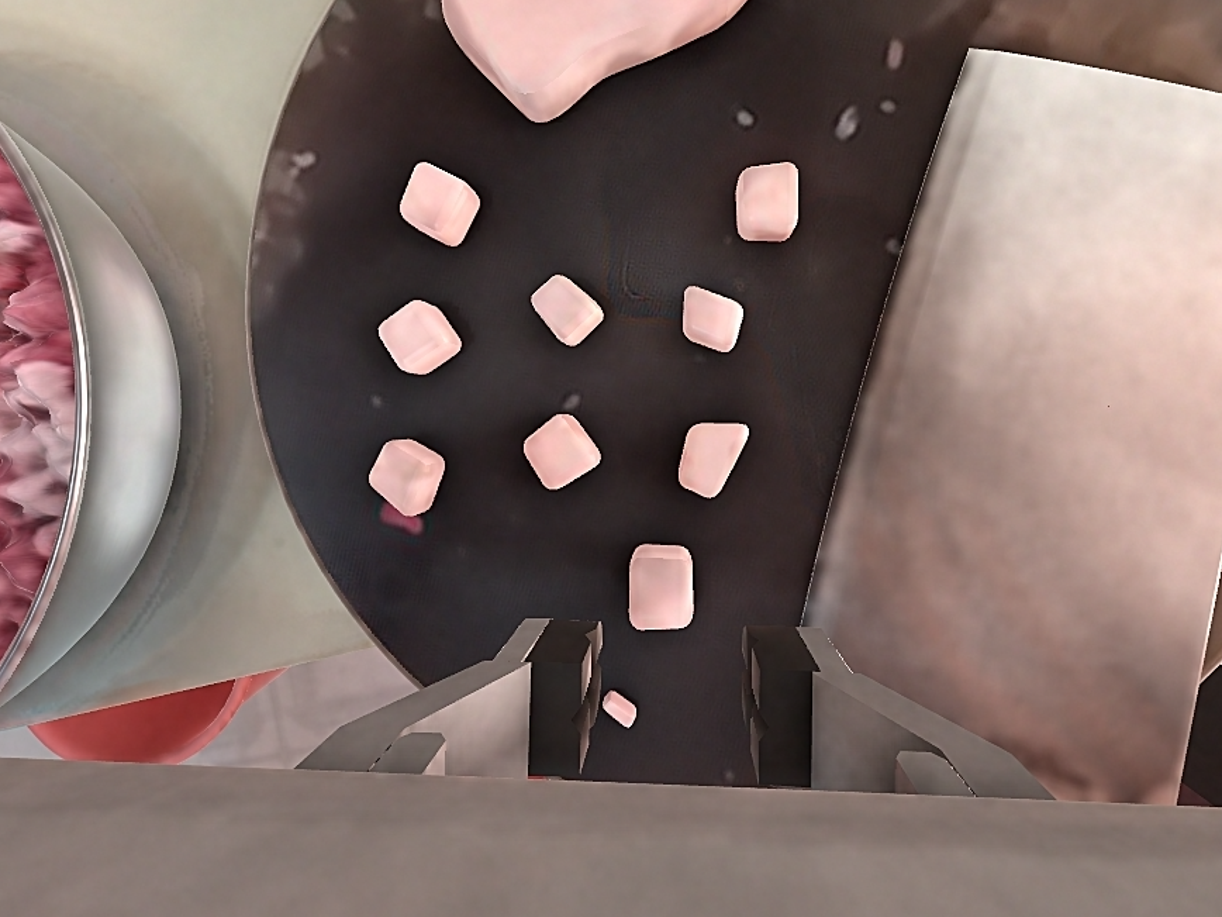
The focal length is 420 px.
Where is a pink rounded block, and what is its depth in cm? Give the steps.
Pixel: (665, 585)
Opposite edges: (629, 586), (692, 586)
Size in the image = 692 - 629 = 63 px
Real size: about 1.6 cm
Distance from the camera = focal length * real size / size in the image = 420 * 1.6 / 63 = 10.7 cm
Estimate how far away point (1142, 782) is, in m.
0.109
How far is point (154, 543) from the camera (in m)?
0.162
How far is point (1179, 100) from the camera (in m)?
0.113
